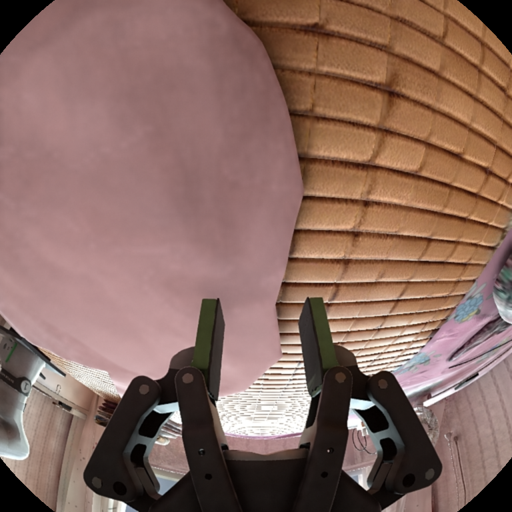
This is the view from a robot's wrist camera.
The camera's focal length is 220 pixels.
gripper advance needed to reach pixel column 268, row 37: 4 centimeters
pixel column 17, row 221 depth along approach from fingertips: 3 centimeters
pixel column 17, row 221 side relative to gripper (left/right): Left
left or right from the gripper to pixel column 119, row 76: Left
